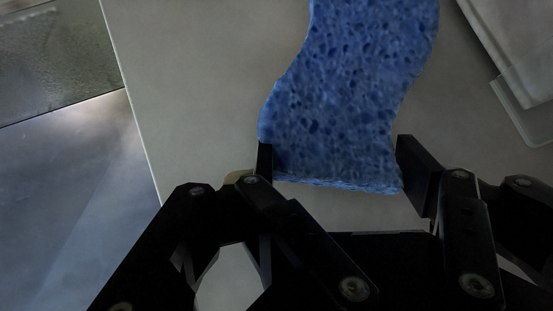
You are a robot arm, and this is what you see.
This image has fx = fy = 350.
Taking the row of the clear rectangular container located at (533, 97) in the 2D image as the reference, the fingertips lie below it.
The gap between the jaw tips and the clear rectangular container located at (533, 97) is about 5 inches.
